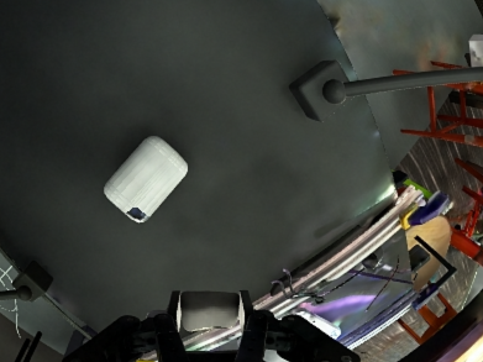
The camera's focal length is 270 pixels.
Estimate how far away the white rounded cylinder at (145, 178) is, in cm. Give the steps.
Real span ≈ 7.8 cm
Opposite edges: (119, 209), (172, 148)
Apparent span = √((172 - 119)² + (209 - 148)²) = 81 px
Distance from the camera = focal length · real span / apparent span = 270 · 7.8 / 81 = 26.0 cm
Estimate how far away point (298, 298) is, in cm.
35.5
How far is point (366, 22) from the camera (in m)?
0.96
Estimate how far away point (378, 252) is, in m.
0.36
